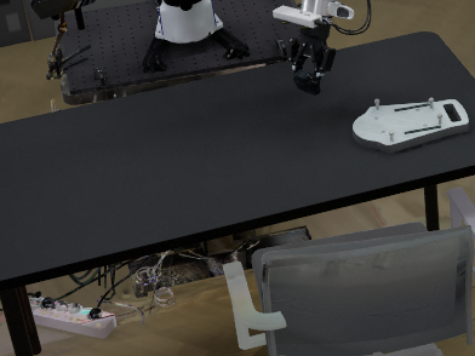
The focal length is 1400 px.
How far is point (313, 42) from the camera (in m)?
3.45
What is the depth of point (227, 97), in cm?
362.5
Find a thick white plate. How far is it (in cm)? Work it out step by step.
Position in the image: (399, 131)
Opposite edges: (352, 126), (468, 124)
Apparent size = √((468 - 352)² + (126 - 124)²) = 116 px
Actual size ≈ 28.2 cm
Distance from the camera = focal length · actual size / apparent size = 1400 · 28.2 / 116 = 340.3 cm
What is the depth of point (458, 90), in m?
3.56
